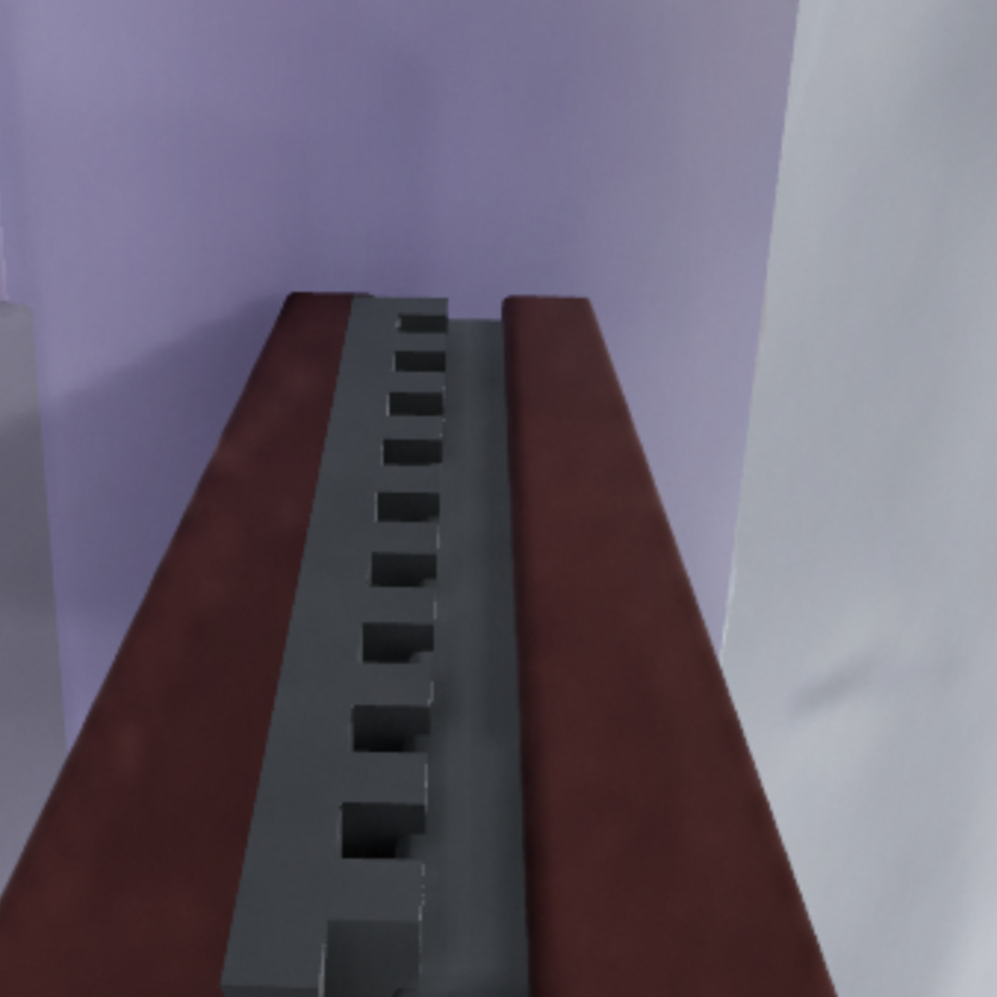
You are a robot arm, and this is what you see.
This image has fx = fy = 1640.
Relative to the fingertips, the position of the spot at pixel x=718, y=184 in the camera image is higher.
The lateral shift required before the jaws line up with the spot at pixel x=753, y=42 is 1.8 cm right.
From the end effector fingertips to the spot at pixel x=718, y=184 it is 3.5 cm.
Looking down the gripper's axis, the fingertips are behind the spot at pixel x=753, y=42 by 3.2 cm.
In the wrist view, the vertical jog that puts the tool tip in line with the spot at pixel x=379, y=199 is 1.2 cm up.
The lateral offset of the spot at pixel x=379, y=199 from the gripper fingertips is 0.3 cm left.
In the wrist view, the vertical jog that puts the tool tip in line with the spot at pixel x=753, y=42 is 1.4 cm up.
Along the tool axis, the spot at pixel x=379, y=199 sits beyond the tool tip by 0.7 cm.
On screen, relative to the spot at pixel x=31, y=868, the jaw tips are higher.
